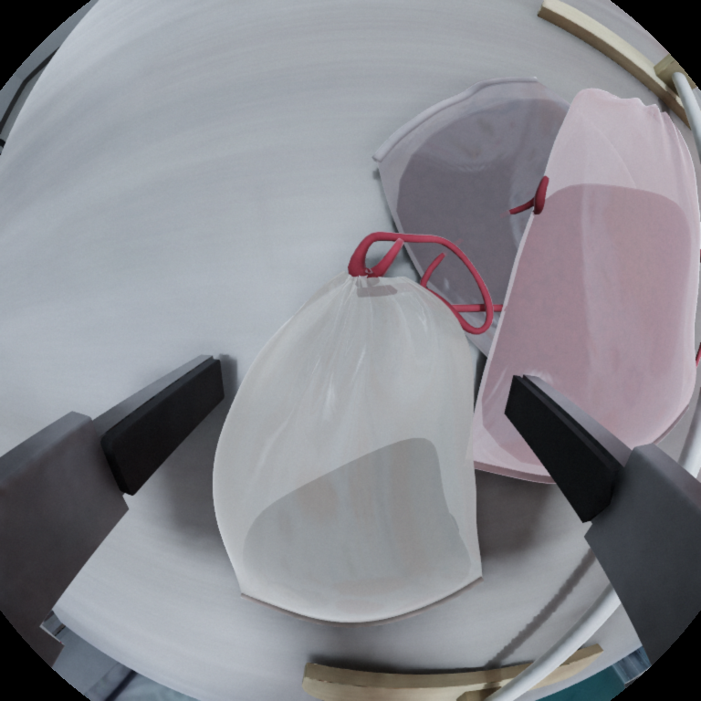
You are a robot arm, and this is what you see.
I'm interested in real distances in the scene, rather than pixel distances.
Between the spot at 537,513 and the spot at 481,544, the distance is 25 mm.
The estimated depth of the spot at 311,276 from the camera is 90 mm.
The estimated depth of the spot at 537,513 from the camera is 90 mm.
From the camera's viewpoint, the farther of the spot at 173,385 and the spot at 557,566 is the spot at 557,566.
